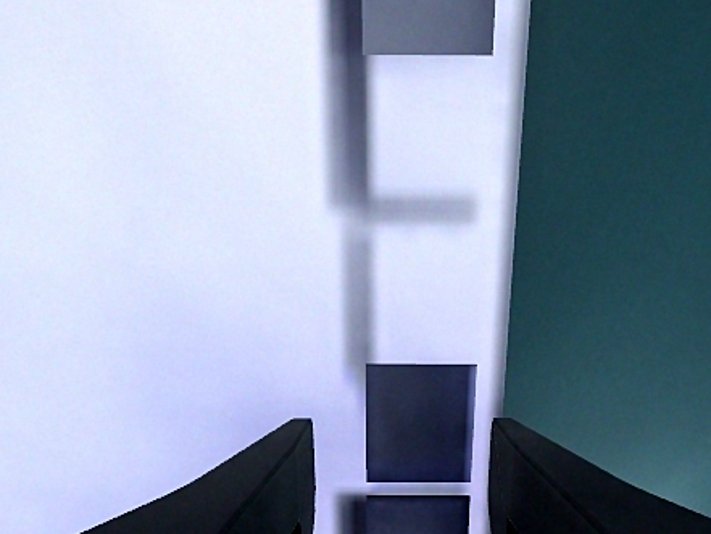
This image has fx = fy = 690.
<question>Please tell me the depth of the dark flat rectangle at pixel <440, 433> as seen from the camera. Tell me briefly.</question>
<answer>The camera is 0.103 m from the dark flat rectangle at pixel <440, 433>.</answer>
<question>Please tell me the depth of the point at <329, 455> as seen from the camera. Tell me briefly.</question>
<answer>The camera is 0.106 m from the point at <329, 455>.</answer>
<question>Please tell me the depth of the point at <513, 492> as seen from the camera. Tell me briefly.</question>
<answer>The camera is 0.077 m from the point at <513, 492>.</answer>
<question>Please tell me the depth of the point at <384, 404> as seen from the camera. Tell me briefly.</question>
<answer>The camera is 0.102 m from the point at <384, 404>.</answer>
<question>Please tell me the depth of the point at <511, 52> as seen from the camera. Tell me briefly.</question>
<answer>The camera is 0.085 m from the point at <511, 52>.</answer>
